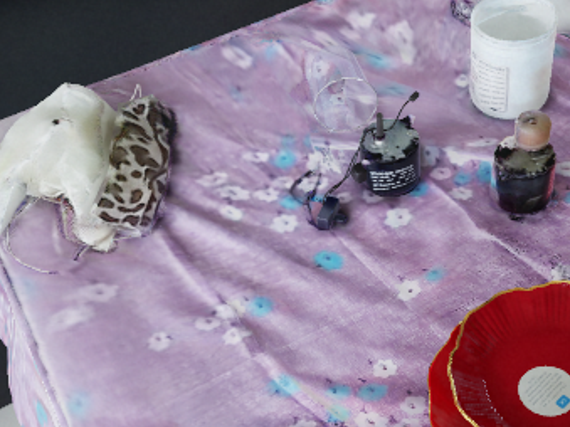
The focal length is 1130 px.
Which one's nearer, the red plate at <527, 345> or pixel <135, 120>?
The red plate at <527, 345>.
Which one's nearer, the black motor at <527, 153> or pixel <501, 424>?
Pixel <501, 424>.
Which one's nearer, the white plastic jar at <513, 46> or pixel <100, 15>?
The white plastic jar at <513, 46>.
Which one's nearer, pixel <145, 226> or pixel <93, 27>?
Pixel <145, 226>.
What's the depth of the leopard print fabric at <137, 184> in this frame?
116.1 cm.
I want to know how far pixel <120, 197> is from the camera.
115.3 cm.
Tell me if pixel <362, 153> is beyond 200 cm from the camera.
No.
Give me the direct distance from pixel <100, 15> to the black motor at <527, 153>.
103.0 cm.
